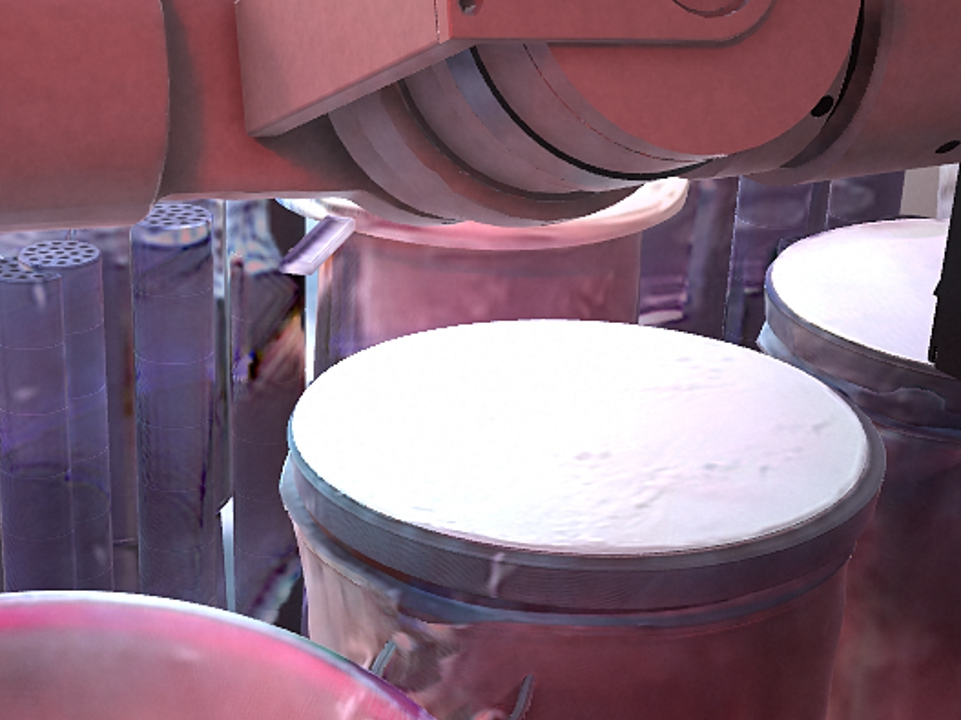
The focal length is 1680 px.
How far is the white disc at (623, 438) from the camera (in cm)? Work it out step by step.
Physical size ≈ 38.2 cm
Edges: (293, 428), (867, 447)
Apparent size = √((867 - 293)² + (447 - 428)²) = 574 px
Distance = focal length · physical size / apparent size = 1680 · 38.2 / 574 = 111.8 cm
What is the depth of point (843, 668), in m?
1.39
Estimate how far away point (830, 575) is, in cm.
106.2
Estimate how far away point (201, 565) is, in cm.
196.2
